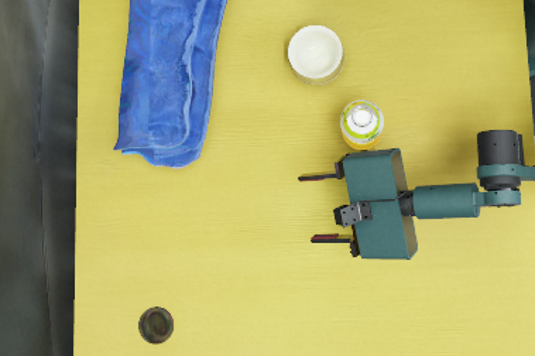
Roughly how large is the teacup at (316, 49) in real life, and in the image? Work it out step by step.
Physical size ≈ 8.9 cm
Edge pixels: (296, 70), (334, 32)
Size in the image = √((334 - 296)² + (70 - 32)²) = 54 px
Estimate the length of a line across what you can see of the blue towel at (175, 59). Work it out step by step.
Physical size ≈ 15.5 cm
Edge pixels: (125, 53), (214, 64)
Size in the image = √((214 - 125)² + (64 - 53)²) = 90 px
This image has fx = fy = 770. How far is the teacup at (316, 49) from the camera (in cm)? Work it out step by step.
Depth = focal length × physical size / size in the image = 770 × 8.9 / 54 = 126.9 cm
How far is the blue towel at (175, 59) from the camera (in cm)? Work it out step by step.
Depth = focal length × physical size / size in the image = 770 × 15.5 / 90 = 132.6 cm
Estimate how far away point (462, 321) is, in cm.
124.5
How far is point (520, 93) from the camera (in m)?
1.297
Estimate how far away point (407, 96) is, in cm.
131.4
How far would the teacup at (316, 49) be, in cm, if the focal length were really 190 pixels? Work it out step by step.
Depth = focal length × physical size / size in the image = 190 × 8.9 / 54 = 31.3 cm
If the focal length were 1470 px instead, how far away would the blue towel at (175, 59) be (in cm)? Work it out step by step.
Depth = focal length × physical size / size in the image = 1470 × 15.5 / 90 = 253.2 cm
